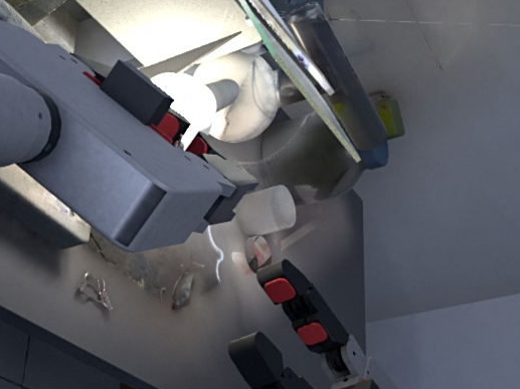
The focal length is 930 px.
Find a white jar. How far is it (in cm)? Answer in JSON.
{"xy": [271, 215], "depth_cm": 143.4}
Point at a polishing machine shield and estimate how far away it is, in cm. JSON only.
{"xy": [265, 25], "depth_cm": 79.8}
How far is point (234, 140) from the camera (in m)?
1.076
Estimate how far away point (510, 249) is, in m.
2.162
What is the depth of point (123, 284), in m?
1.159
